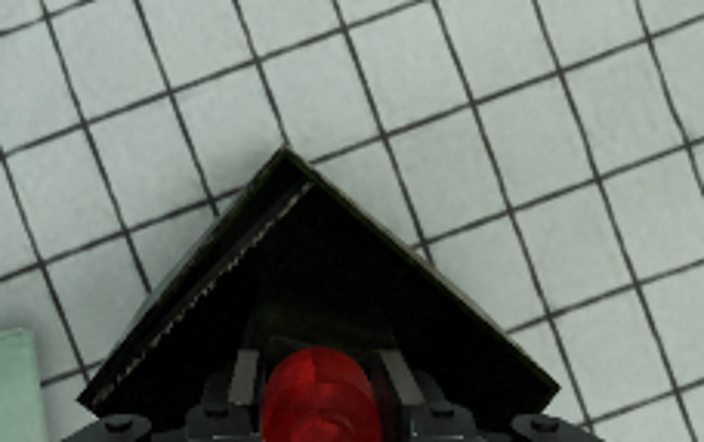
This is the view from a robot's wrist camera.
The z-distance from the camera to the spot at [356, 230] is 29.4 centimeters.
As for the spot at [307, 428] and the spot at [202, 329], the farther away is the spot at [202, 329].
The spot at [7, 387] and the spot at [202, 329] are 8.3 centimeters apart.
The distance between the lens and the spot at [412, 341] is 30.2 centimeters.
